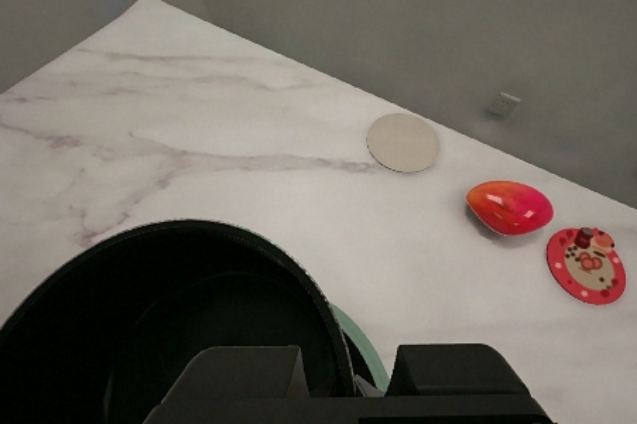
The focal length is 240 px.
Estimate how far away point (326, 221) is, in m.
0.346
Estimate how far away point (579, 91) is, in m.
0.878
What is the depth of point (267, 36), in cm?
126.0
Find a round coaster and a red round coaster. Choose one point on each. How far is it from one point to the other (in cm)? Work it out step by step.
Round coaster: at (383, 139), depth ≈ 40.3 cm
Red round coaster: at (591, 267), depth ≈ 34.2 cm
Offset across the image ≈ 34.9 cm
Depth offset = 40.3 − 34.2 = 6.1 cm
Straight-line distance = √(offset across the image² + depth offset²) = √(34.9² + 6.1²) = 35.4 cm
